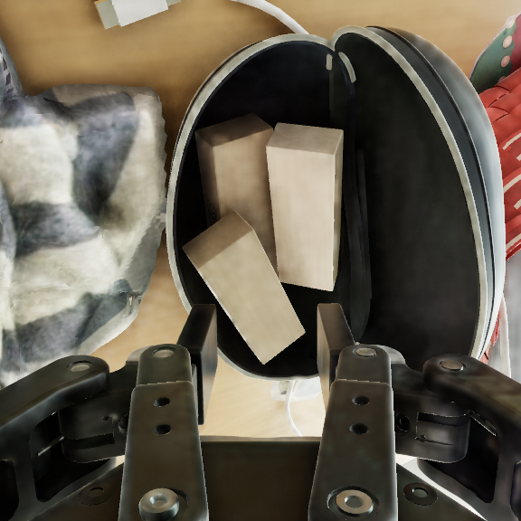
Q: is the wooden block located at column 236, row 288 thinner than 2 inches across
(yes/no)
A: yes
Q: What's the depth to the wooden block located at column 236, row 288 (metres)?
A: 0.211
